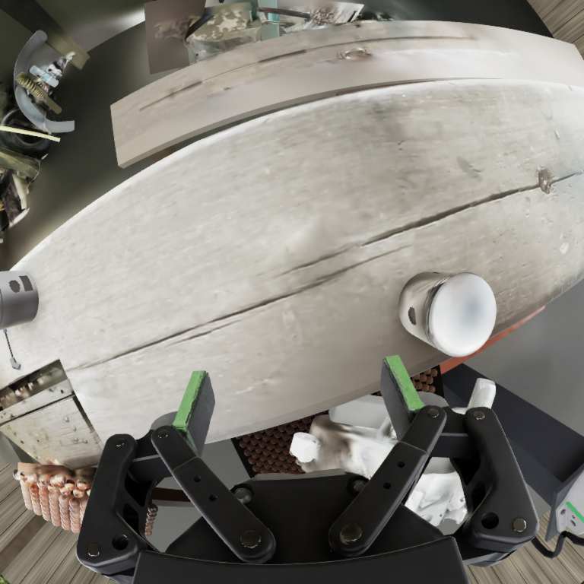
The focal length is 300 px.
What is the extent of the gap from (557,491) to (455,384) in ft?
2.148

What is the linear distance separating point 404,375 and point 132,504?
0.413 feet

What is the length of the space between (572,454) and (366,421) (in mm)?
540

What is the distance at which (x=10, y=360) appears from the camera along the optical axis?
271 millimetres

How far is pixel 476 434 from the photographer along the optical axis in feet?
0.272

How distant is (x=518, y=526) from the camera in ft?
0.151

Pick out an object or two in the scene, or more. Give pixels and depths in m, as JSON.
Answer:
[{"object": "silver piston", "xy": [464, 322], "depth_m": 0.199}]

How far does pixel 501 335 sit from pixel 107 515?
3.649 ft

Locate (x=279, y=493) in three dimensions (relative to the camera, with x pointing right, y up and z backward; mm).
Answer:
(-4, -63, -77)

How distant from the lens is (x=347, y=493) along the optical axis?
7.5 centimetres

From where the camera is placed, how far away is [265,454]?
60.5cm

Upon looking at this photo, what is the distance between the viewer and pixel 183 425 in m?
0.105

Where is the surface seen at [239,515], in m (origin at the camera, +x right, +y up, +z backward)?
(-0.015, -0.062, -0.065)

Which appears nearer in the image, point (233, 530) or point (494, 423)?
point (233, 530)

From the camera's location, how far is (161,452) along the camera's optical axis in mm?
90

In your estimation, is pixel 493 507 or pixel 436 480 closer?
pixel 493 507

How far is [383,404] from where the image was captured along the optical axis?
1.795 feet

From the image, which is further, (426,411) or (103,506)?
(426,411)
